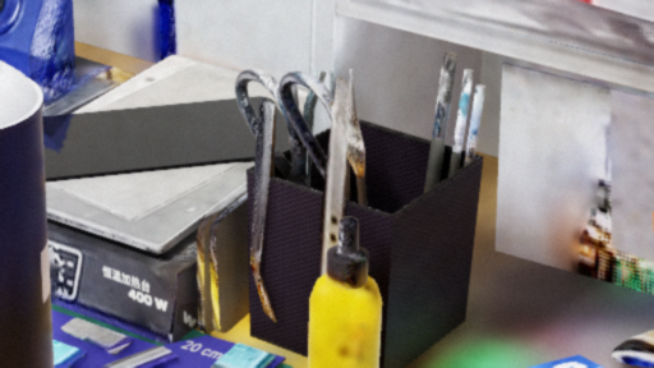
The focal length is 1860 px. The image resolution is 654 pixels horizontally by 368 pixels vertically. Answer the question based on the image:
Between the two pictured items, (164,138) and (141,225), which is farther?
(164,138)

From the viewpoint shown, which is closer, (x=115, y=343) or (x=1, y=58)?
(x=115, y=343)

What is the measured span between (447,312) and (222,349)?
0.12 metres

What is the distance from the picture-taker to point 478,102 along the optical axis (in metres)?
0.93

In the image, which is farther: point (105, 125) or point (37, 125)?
point (105, 125)

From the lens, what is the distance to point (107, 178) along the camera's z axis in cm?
100.7

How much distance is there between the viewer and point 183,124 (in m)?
1.06

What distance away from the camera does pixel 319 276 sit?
92.6 cm

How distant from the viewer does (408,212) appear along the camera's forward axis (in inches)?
35.29

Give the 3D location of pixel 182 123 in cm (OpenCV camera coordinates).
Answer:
(-8.3, -3.5, 106.3)

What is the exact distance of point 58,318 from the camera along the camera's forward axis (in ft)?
3.18

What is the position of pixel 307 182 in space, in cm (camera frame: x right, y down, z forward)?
(-1.0, -0.1, 94.7)

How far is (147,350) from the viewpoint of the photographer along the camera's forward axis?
0.94 meters

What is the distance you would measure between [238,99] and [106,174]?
0.393ft

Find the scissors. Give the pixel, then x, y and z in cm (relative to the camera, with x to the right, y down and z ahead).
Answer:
(302, 137), at (-1.2, -2.3, 90.6)

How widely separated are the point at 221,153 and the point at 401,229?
0.17 m

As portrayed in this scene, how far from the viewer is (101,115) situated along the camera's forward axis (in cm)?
106.8

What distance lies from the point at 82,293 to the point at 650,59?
32.2cm

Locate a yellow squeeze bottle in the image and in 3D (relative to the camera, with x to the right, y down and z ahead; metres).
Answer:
(332, 326), at (0.003, 0.068, 0.883)
